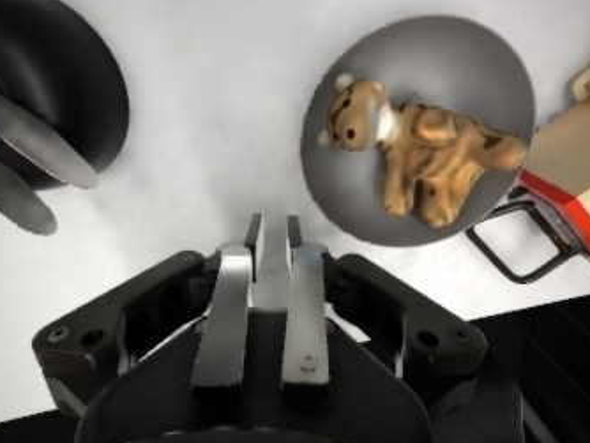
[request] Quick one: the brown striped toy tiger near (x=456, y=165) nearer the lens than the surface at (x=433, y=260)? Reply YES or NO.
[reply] YES.
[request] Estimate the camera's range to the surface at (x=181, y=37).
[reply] Around 23.8 centimetres.
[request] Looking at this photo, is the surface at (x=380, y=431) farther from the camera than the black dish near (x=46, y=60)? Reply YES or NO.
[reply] NO.
